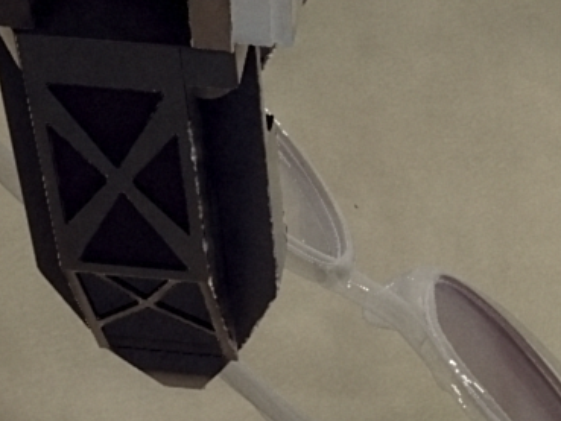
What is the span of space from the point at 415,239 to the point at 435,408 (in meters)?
0.031

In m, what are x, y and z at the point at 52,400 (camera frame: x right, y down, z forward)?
(-0.033, 0.028, 0.422)

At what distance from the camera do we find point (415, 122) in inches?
19.83

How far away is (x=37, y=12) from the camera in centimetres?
29.7

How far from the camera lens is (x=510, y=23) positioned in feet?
1.750

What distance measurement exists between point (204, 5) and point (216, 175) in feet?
0.121

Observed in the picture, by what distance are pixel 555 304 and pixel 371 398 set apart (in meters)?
0.055

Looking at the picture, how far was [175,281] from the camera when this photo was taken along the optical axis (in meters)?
0.325

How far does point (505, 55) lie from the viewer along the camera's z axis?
0.529m

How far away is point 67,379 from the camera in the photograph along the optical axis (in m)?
0.426

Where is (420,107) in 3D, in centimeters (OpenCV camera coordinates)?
(2.4, -1.8, 50.6)

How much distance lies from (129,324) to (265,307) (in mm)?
17

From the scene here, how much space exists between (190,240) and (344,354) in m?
0.152

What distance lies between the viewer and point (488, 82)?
522 mm

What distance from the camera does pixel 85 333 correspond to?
0.432m

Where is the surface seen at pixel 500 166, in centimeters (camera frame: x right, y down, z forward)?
(3.9, -0.8, 51.5)

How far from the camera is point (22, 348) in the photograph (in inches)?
16.64
